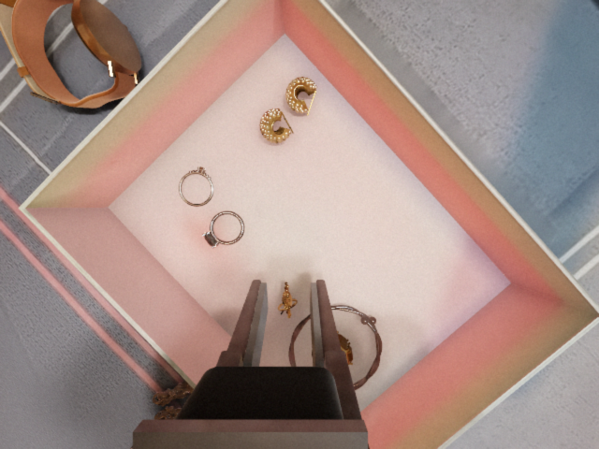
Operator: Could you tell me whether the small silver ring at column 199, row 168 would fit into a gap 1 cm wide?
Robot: No.
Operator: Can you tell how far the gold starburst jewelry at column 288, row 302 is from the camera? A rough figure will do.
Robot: 15 cm.
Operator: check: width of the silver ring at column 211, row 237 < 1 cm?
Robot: No.
